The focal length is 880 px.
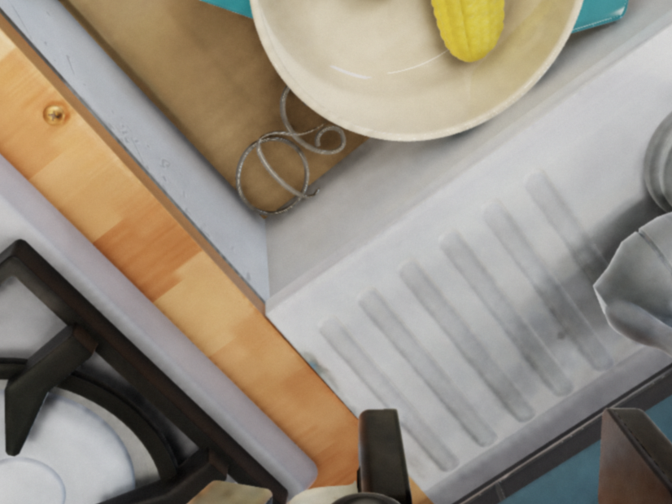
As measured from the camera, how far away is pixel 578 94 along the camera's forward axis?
300 mm

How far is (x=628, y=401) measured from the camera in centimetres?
34.4

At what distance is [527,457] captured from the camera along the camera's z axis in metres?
0.356

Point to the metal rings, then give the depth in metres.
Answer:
(269, 212), 0.402 metres

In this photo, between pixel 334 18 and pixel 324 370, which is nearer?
pixel 324 370

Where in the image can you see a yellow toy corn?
(459, 14)

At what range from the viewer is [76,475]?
31.8 cm

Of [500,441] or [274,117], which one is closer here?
[500,441]

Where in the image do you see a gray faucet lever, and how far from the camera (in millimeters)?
[659, 273], 262 millimeters

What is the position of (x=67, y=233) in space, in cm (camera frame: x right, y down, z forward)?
(-9.1, -0.6, 29.8)

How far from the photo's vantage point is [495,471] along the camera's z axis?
35.9cm

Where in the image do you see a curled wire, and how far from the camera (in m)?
(312,148), 0.390 m

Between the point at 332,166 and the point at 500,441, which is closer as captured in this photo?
the point at 500,441

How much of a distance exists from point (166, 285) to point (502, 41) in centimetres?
17.1

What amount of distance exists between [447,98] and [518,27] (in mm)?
41

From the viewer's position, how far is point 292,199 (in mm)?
416

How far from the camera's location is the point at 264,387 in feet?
1.098

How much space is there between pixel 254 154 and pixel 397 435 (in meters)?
0.254

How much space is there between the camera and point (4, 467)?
31.1cm

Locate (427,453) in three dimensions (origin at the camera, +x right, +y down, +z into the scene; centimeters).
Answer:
(3.7, 8.0, 35.3)

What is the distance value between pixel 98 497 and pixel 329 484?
9.0 cm
